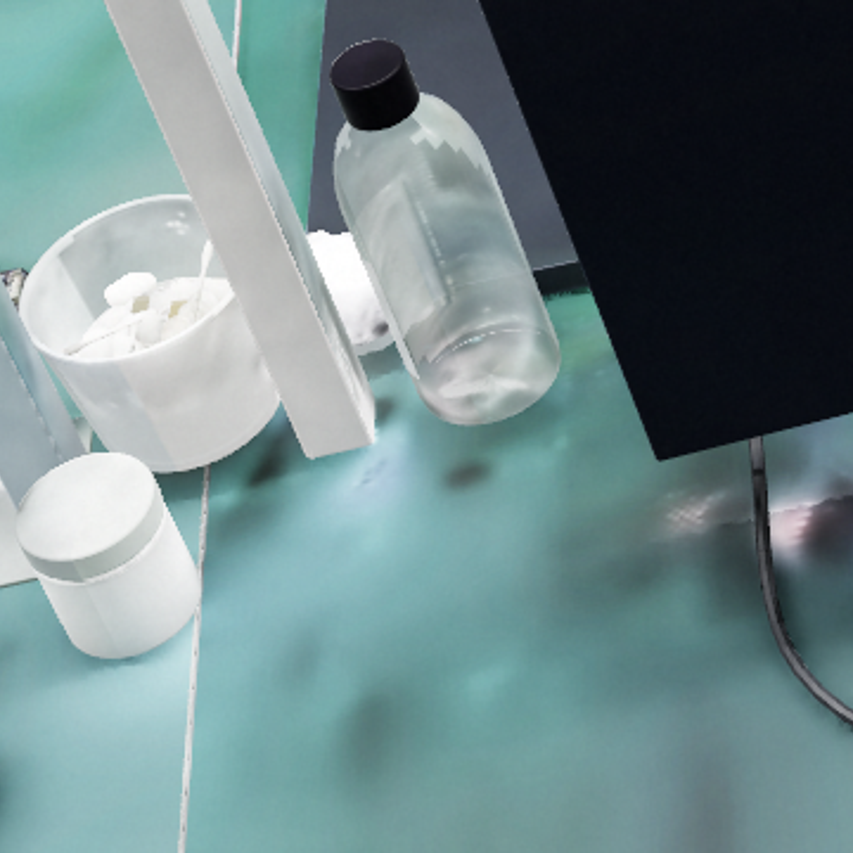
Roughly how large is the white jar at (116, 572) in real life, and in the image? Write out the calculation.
Actual span ≈ 8.8 cm
Edge pixels: (62, 464), (154, 648)
Span in the image = sqrt((154 - 62)^2 + (648 - 464)^2) = 206 px
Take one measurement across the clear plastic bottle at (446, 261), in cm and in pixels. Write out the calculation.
Actual span ≈ 6.5 cm
Edge pixels: (374, 290), (517, 234)
Span in the image = sqrt((517 - 374)^2 + (290 - 234)^2) = 154 px
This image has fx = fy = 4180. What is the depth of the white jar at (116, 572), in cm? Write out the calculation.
Depth = focal length * actual span / span in the image = 4180 * 8.8 / 206 = 178.6 cm
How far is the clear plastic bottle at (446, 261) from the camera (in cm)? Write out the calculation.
Depth = focal length * actual span / span in the image = 4180 * 6.5 / 154 = 176.4 cm
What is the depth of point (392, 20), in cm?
202.5
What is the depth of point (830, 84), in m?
1.552
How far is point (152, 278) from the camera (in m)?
1.874
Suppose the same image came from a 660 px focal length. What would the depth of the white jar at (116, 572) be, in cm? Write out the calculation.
Depth = focal length * actual span / span in the image = 660 * 8.8 / 206 = 28.2 cm
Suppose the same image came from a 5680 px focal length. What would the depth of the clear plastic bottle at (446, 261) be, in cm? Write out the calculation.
Depth = focal length * actual span / span in the image = 5680 * 6.5 / 154 = 239.7 cm
